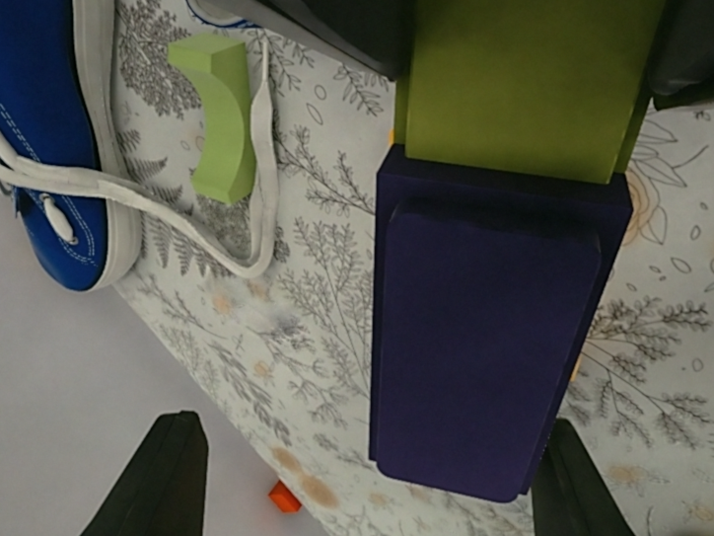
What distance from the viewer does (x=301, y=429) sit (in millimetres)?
425

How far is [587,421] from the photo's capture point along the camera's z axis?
0.274m

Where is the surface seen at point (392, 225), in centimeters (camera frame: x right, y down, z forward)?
(0.5, -0.5, 6.9)

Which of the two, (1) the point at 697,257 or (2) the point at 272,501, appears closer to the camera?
(1) the point at 697,257

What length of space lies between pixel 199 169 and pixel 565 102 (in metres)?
0.255

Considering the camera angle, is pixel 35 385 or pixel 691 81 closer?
pixel 691 81

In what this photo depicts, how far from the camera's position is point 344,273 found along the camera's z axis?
12.16 inches

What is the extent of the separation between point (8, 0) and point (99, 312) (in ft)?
0.888

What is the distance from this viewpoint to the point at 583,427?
27.8 centimetres

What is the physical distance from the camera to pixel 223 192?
0.285 m

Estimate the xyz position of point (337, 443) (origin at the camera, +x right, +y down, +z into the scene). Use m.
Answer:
(-0.014, 0.133, 0.409)

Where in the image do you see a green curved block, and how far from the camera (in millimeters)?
[217, 173], 289 millimeters

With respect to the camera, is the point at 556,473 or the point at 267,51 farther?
the point at 267,51

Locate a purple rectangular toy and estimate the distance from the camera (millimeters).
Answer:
(486, 368), 79 millimeters

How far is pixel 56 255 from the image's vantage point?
0.377 metres

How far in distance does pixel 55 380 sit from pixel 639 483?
41.0 centimetres

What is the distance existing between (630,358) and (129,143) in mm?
306

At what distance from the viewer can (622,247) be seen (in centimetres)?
21.8

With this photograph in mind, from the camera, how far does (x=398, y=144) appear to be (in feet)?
0.252
